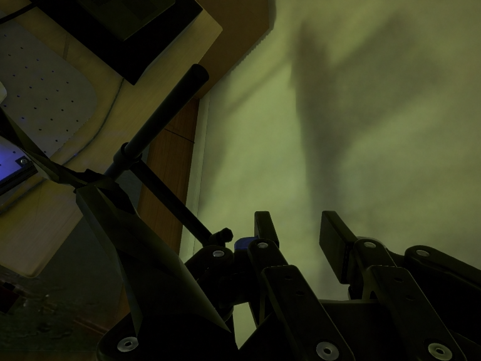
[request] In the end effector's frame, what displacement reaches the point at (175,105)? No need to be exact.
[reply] Left 12 cm; up 5 cm; forward 31 cm.
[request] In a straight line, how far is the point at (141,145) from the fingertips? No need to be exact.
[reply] ~43 cm.
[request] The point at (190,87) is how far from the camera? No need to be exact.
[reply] ~42 cm.
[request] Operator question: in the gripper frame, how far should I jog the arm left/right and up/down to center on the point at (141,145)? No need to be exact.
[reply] Left 19 cm; down 2 cm.
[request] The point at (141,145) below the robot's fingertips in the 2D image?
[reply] No.
